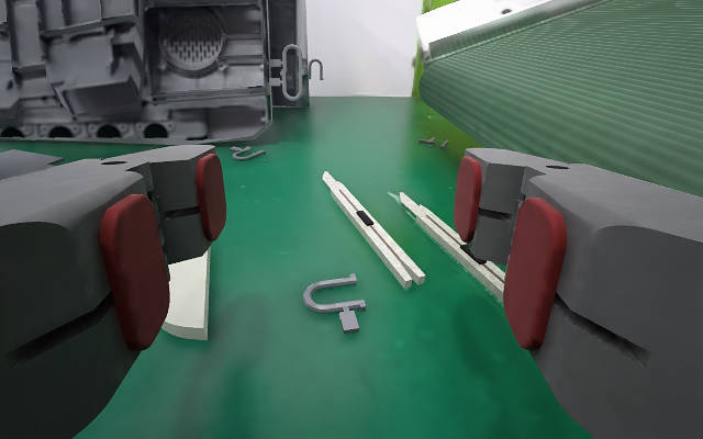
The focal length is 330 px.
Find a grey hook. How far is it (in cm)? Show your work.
Pixel: (349, 327)
Edges: (315, 312), (364, 300)
Span in pixels = sqrt((364 - 315)^2 + (312 - 300)^2) = 50 px
True span: about 2.7 cm
Depth = focal length * true span / span in pixels = 330 * 2.7 / 50 = 17.8 cm
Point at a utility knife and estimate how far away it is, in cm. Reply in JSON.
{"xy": [371, 226], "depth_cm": 24.1}
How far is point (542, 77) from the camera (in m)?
0.27
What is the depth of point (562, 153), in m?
0.19
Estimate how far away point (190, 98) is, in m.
0.38
